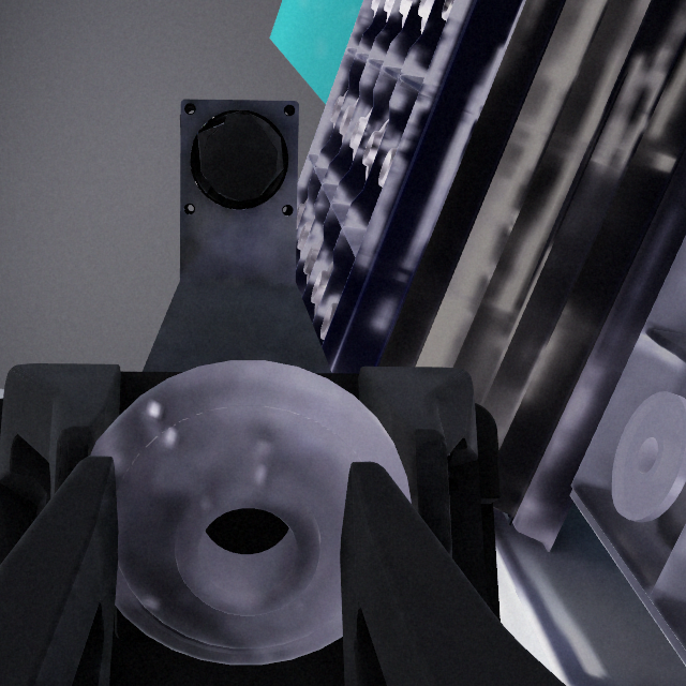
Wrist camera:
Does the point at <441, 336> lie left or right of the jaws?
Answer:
right
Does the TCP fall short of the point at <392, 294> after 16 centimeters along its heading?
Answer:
Yes
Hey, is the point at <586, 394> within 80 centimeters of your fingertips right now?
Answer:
Yes
